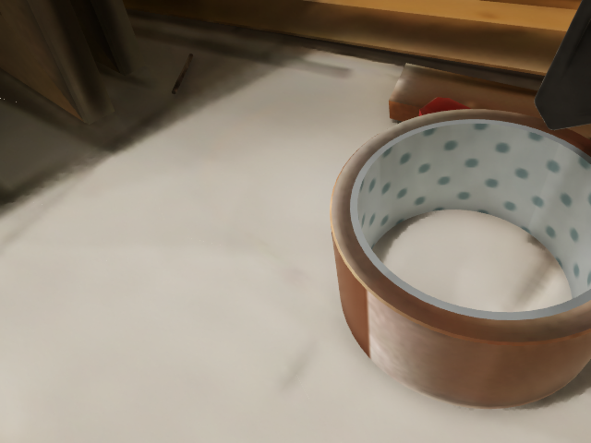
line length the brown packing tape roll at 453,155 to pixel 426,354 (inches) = 3.5
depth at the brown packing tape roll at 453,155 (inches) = 7.7
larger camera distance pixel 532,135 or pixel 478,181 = pixel 478,181
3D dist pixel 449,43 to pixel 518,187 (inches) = 4.7
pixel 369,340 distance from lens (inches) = 6.6
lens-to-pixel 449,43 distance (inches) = 10.7
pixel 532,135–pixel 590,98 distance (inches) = 1.6
